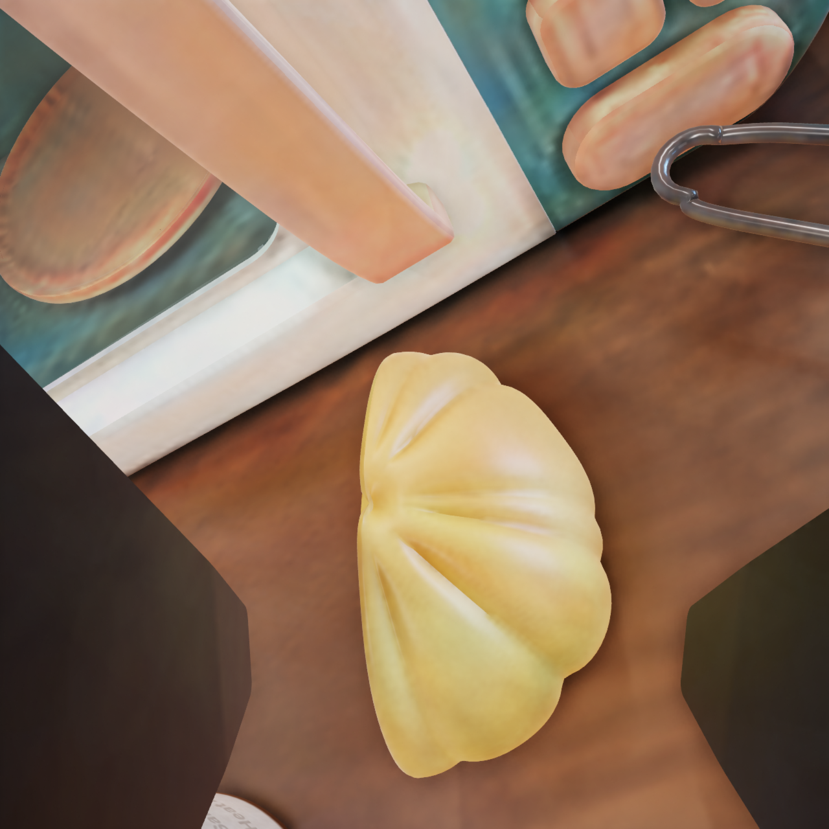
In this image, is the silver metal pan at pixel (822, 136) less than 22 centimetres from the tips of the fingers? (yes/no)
Yes
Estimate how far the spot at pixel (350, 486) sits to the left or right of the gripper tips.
Left 2.0 centimetres
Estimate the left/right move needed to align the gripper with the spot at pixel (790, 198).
Right 6.0 centimetres
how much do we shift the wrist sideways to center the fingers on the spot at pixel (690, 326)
Right 4.3 centimetres
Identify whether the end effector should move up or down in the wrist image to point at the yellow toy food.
Up
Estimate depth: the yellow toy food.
Roughly 10.1 centimetres
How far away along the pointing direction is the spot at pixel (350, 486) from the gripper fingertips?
Roughly 6.7 centimetres
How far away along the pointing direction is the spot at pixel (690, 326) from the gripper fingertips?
Roughly 5.4 centimetres
